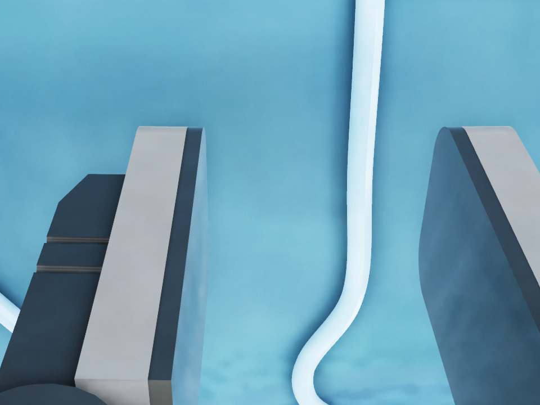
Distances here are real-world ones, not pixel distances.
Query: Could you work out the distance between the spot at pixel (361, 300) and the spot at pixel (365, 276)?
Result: 0.5 centimetres
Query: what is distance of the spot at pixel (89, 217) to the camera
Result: 7.7 centimetres
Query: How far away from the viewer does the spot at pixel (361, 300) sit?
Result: 13.5 centimetres
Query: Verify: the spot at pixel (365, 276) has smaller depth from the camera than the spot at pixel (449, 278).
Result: No
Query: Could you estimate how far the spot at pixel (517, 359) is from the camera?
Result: 6.5 centimetres
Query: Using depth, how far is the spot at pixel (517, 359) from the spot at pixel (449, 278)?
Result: 2.0 centimetres
